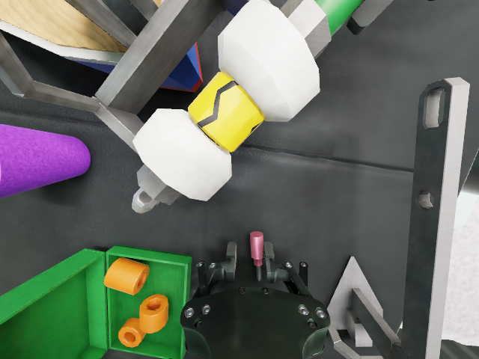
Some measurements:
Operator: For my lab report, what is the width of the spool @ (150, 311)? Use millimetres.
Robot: roughly 30 mm
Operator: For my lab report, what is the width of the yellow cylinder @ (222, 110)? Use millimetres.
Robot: roughly 29 mm
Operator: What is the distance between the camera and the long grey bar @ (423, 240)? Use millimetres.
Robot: roughly 111 mm
